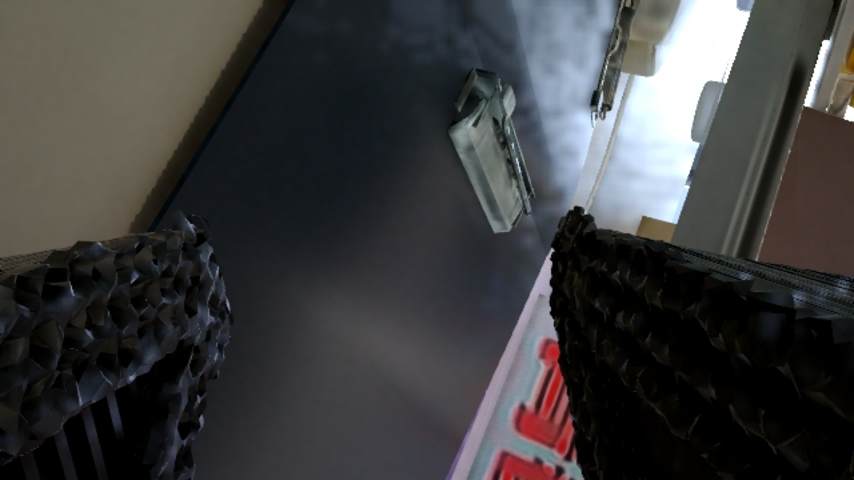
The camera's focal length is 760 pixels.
wrist-cam end effector alignment to point (83, 70) = 66 mm to the left, 12 mm up
point (446, 182) left or right of hand = right
fingertips to point (399, 199) = 173 mm
end effector to point (83, 70) axial = 63 mm
